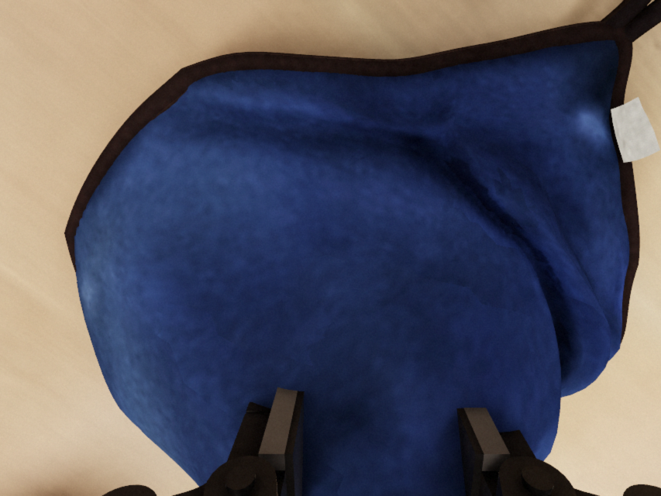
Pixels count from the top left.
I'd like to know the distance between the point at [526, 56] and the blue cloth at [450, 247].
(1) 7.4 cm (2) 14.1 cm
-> (1) 7.4 cm
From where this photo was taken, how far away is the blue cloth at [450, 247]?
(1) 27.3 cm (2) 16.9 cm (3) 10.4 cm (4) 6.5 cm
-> (3) 10.4 cm
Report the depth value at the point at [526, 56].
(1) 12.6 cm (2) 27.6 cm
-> (1) 12.6 cm
